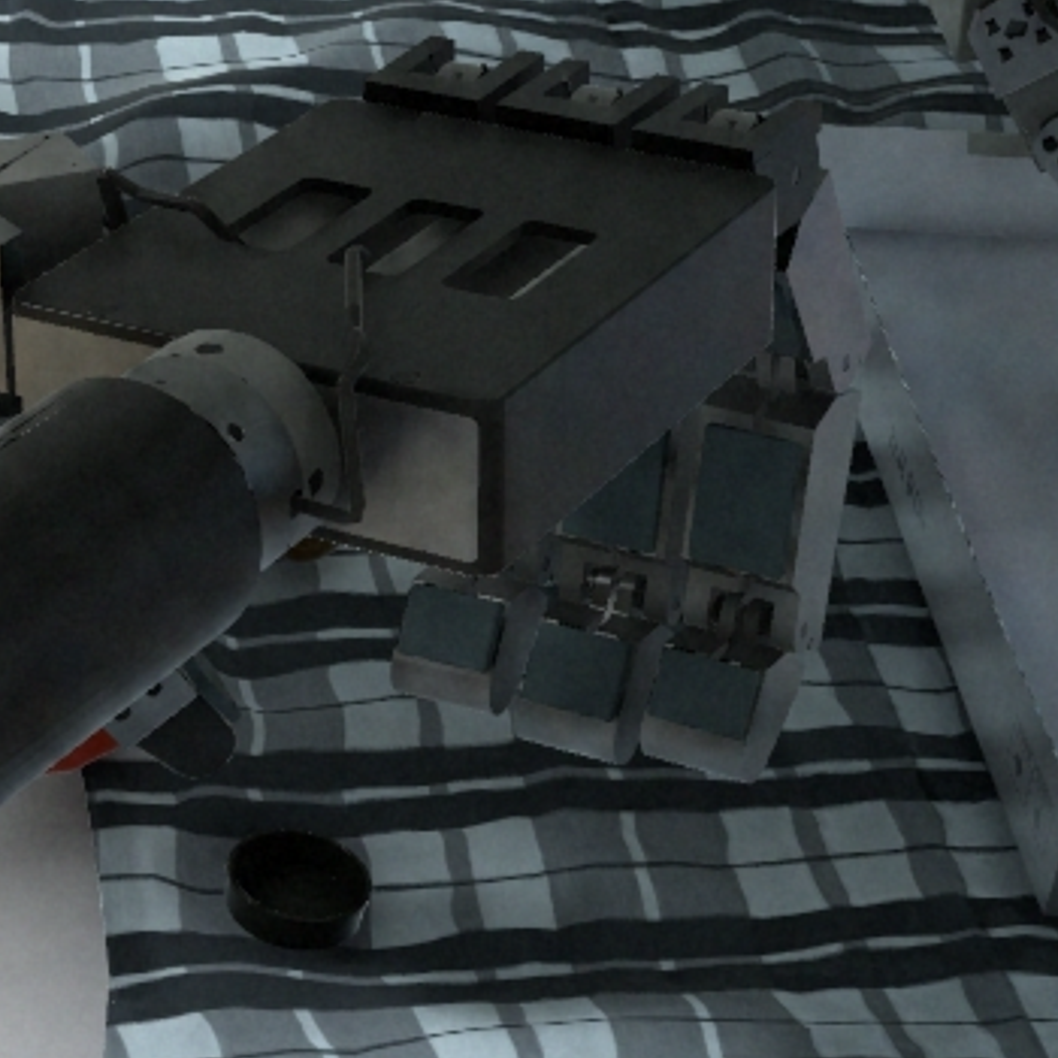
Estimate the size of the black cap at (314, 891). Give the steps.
Physical size ≈ 3.4 cm
Endpoints: (226, 879), (368, 899)
Apparent size = √((368 − 226)² + (899 − 879)²) = 143 px
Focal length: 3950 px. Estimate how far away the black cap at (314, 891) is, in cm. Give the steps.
Depth = focal length × physical size / apparent size = 3950 × 3.4 / 143 = 93.9 cm
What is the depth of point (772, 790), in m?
0.934
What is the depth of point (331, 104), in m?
0.806
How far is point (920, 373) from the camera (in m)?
1.079
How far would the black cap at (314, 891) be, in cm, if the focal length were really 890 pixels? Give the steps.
Depth = focal length × physical size / apparent size = 890 × 3.4 / 143 = 21.2 cm
